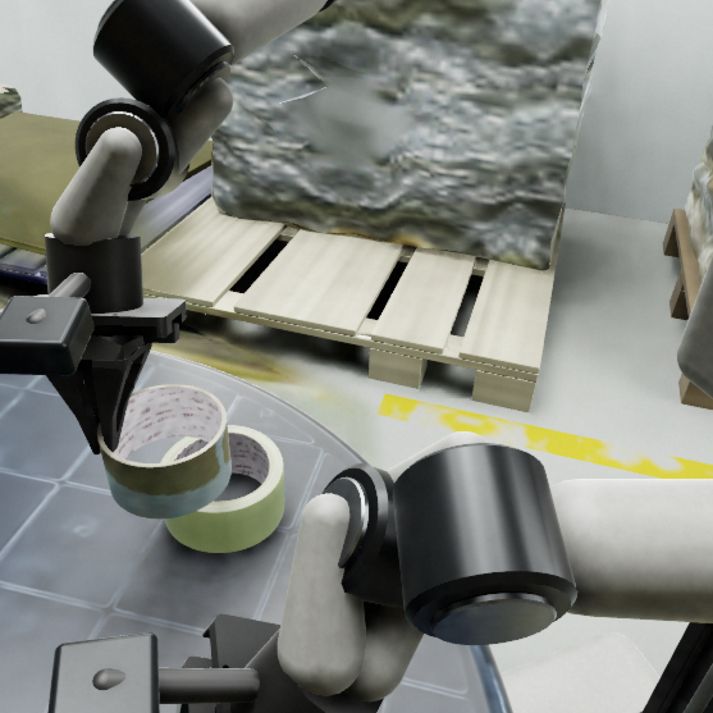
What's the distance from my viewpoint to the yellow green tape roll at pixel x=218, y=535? 0.533 metres
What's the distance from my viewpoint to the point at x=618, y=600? 0.263 metres
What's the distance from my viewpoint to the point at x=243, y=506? 0.525 metres
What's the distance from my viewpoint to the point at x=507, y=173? 1.969 metres
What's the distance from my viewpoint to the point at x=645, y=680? 1.018 metres
